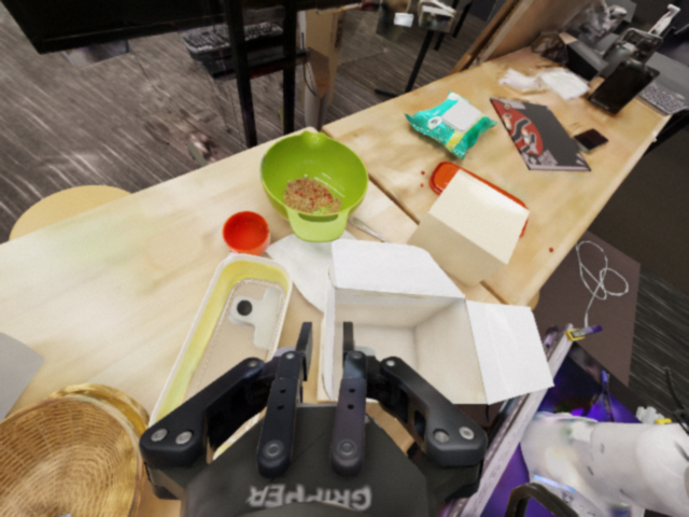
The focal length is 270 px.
How far does the wicker basket at (115, 442) lie from the point of view of this shot?
~296 mm.
How far away from the viewer does the green bowl at (315, 157) sit?
~546 mm.
How far back from the lens is the surface at (382, 254)?
~396 mm.
Report the depth value at the cream box at (464, 238).
~450 mm.
How much farther from the viewer is the surface at (660, 125) than the surface at (264, 266)?
~619 mm.
What's the depth to the surface at (551, 247)?
~615 mm.
Could you figure out which of the surface at (501, 201) and the surface at (183, 481) is farther away?
The surface at (501, 201).
Say the depth of the surface at (441, 413).
~114 mm.
